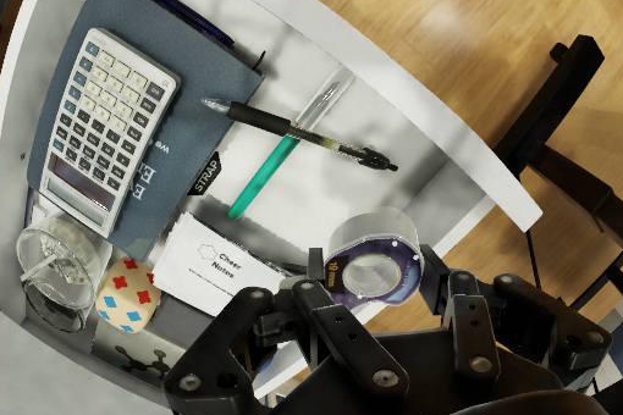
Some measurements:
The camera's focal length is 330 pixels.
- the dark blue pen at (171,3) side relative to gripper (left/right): Left.
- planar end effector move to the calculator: 17.4 centimetres to the left, 6.0 centimetres up.
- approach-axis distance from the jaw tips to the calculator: 2.8 centimetres.
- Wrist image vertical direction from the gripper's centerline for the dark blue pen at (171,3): Up.
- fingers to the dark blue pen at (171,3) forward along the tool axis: 4.0 centimetres.
